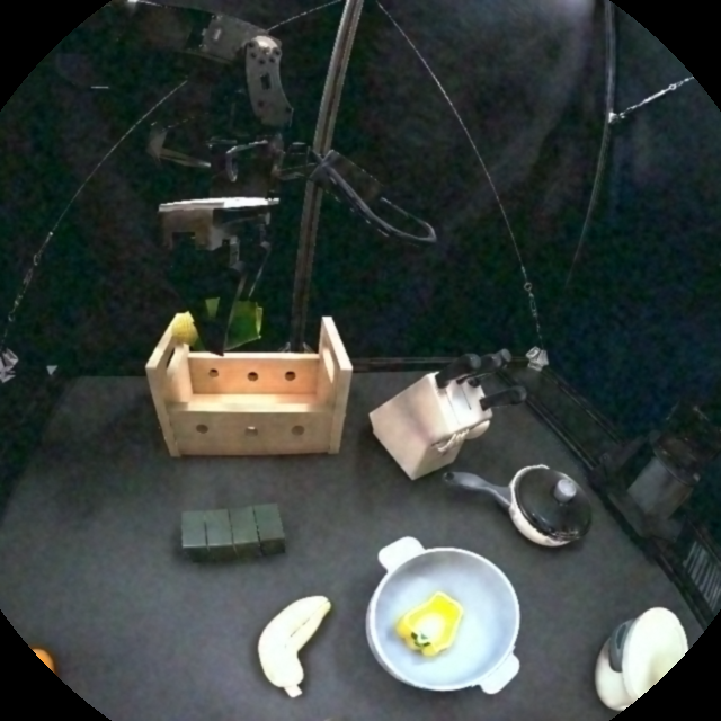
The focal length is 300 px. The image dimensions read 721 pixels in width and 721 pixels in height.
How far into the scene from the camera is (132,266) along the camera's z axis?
33.2 centimetres

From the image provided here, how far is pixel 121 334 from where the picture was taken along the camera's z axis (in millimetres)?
374

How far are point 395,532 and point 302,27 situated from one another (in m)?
0.635

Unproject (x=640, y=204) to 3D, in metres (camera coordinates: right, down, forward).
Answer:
(0.578, -0.322, 0.370)

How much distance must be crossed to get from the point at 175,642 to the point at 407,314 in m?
0.547

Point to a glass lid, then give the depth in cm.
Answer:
(561, 498), 26.6 cm

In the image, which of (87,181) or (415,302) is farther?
(415,302)

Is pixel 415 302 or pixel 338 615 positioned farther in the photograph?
pixel 415 302

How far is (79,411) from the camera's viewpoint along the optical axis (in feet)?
0.971

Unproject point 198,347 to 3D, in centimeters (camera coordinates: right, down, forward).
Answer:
(-13.2, -1.1, 22.2)

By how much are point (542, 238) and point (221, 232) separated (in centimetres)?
61.9

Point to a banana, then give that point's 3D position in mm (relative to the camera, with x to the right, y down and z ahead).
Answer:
[284, 665], at (-52, 210, 127)

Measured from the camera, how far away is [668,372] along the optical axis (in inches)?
14.95

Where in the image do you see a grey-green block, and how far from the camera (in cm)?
(246, 543), 20.3 cm

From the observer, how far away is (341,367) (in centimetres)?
29.0

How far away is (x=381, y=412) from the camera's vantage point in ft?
1.214

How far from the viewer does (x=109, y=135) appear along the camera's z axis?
0.220 metres

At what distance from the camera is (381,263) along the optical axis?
0.456 m

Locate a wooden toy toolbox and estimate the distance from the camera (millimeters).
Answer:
[220,408], 285 millimeters

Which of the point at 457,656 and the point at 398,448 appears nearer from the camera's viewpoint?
the point at 457,656

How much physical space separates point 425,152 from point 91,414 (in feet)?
2.031
